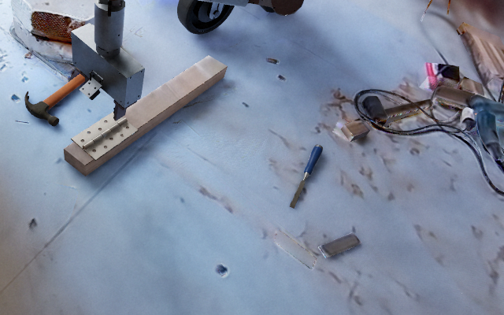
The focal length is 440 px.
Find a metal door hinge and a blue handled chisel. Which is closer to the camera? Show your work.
Metal door hinge: pixel (105, 135), depth ≈ 98.0 cm
Blue handled chisel: pixel (311, 161), depth ≈ 115.5 cm
Depths: 98.0 < 115.5
Closer to the camera: metal door hinge
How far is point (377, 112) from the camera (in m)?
1.317
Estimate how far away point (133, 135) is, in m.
1.031
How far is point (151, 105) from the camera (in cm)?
107.8
